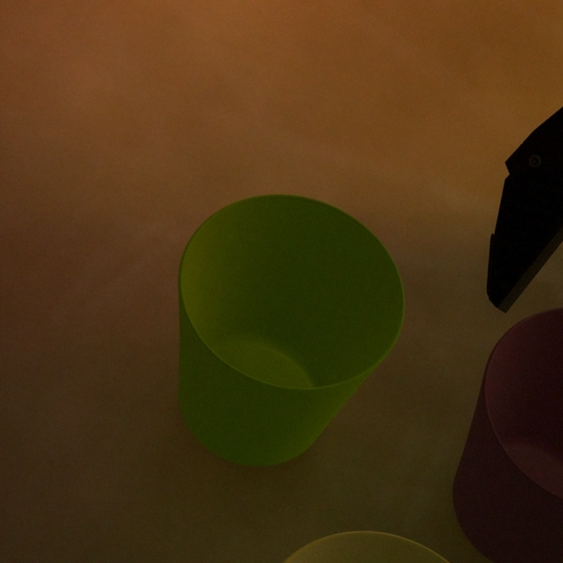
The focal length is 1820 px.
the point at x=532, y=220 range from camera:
62.1 cm.
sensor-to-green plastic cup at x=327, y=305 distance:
68.4 cm.
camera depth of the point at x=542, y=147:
62.3 cm.
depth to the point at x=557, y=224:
61.9 cm.
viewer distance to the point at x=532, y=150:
62.3 cm.
